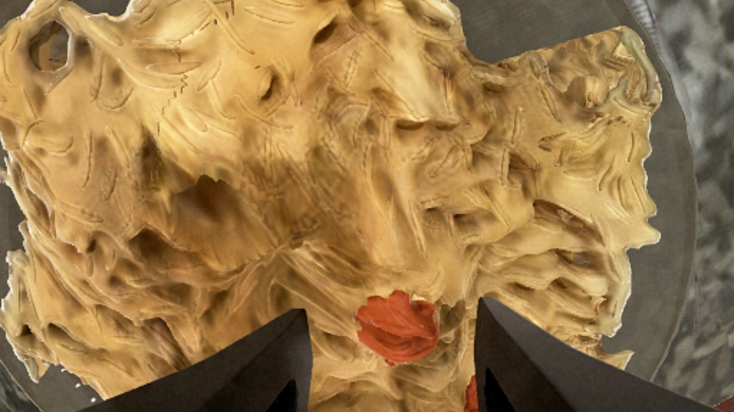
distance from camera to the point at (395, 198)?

3.8 inches, roughly.

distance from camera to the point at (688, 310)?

5.7 inches, roughly.

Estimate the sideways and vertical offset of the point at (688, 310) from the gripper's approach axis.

The gripper should go 4.1 inches right and 1.3 inches down.

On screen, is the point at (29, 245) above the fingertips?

Yes.

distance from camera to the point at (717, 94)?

4.5 inches, roughly.

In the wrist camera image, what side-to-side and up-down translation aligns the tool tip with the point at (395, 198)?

You'd go 0.0 inches right and 0.9 inches up.

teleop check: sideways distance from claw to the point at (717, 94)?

I'd say 3.7 inches right.

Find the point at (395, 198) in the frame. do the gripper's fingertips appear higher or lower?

The gripper's fingertips are lower in the frame.

